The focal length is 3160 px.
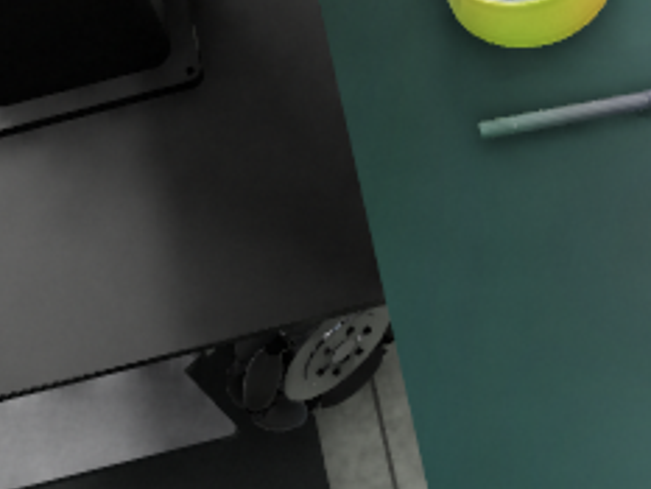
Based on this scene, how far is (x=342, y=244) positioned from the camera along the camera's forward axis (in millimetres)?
2180

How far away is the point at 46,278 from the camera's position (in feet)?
7.245

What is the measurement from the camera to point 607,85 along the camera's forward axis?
1.717 metres

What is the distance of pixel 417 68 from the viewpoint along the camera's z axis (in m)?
1.740

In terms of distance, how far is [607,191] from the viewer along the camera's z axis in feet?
5.549

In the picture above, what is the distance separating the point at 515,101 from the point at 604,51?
0.185 ft

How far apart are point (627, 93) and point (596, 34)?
40 mm

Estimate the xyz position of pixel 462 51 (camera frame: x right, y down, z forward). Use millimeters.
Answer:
(75, -106, 1739)

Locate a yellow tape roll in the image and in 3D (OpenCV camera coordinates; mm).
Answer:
(585, 1), at (141, -131, 1711)

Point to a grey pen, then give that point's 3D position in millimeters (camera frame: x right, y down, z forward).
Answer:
[546,115], at (119, -69, 1705)

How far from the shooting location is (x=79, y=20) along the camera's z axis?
2.169m

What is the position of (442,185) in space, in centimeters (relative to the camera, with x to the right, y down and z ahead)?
(6.3, -3.2, 170.9)

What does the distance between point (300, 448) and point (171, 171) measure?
34.2 cm

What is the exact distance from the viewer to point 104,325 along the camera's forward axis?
7.171ft

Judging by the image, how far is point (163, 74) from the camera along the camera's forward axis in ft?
7.364

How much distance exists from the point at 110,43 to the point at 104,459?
0.324 metres
